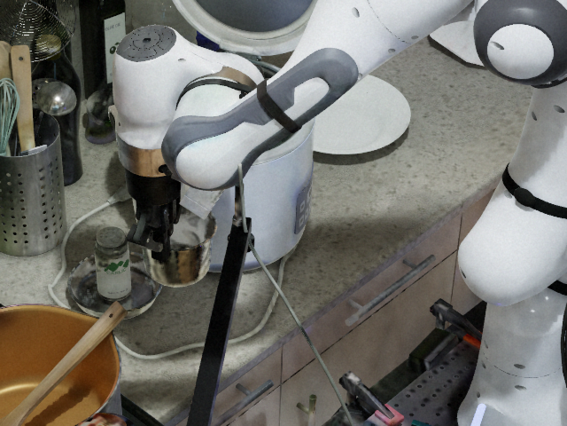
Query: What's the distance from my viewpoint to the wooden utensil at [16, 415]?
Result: 1.91 m.
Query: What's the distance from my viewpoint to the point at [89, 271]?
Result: 2.28 m.
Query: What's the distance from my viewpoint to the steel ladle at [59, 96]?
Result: 2.27 m.
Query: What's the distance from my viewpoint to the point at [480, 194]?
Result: 2.48 m.
